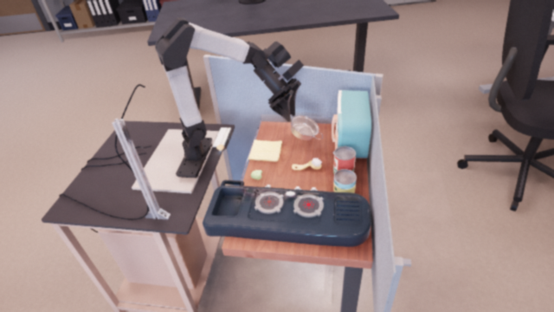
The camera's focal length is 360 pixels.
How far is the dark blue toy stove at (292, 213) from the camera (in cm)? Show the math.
Actual size ≈ 44.4 cm
Endpoints: (208, 207), (370, 220)
Size in the image = √((370 − 208)² + (220 − 207)²) = 163 px
Distance = focal length × actual size / size in the image = 360 × 44.4 / 163 = 98.1 cm
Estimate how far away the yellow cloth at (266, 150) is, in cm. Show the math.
Actual size ≈ 10.4 cm
Endpoints: (251, 149), (280, 151)
Size in the image = √((280 − 251)² + (151 − 149)²) = 29 px
Distance = focal length × actual size / size in the image = 360 × 10.4 / 29 = 129.1 cm
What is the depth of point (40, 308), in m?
1.640
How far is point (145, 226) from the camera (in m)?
1.045
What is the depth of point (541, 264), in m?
1.646
